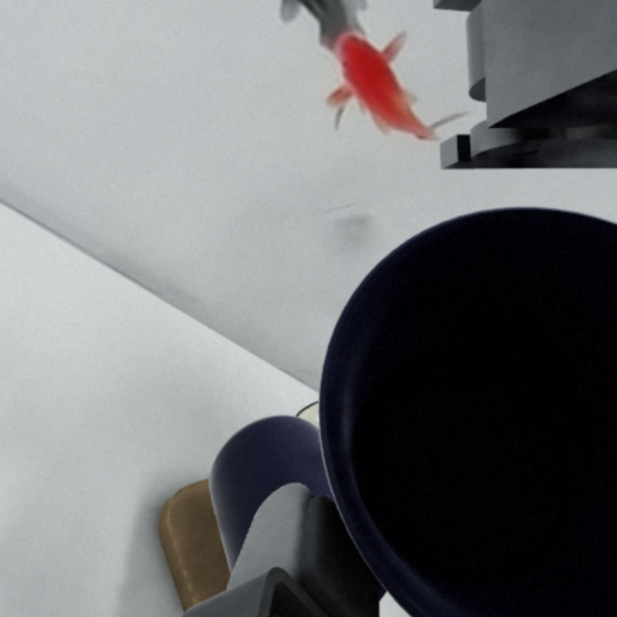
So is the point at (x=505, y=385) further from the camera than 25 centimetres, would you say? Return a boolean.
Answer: false
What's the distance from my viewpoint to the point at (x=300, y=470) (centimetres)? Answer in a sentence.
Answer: The distance between the lens and the point at (x=300, y=470) is 25.2 centimetres.
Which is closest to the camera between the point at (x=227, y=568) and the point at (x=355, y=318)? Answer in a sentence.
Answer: The nearer to the camera, of the point at (x=227, y=568) and the point at (x=355, y=318), is the point at (x=355, y=318).
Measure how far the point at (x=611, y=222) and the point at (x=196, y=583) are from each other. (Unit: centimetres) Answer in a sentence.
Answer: Between the point at (x=611, y=222) and the point at (x=196, y=583), the distance is 30.2 centimetres.
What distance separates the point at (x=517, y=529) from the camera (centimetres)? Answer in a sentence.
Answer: The camera sees the point at (x=517, y=529) at a depth of 15.2 centimetres.
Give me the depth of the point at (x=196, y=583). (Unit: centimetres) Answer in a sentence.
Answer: In camera coordinates, the point at (x=196, y=583) has a depth of 29.8 centimetres.
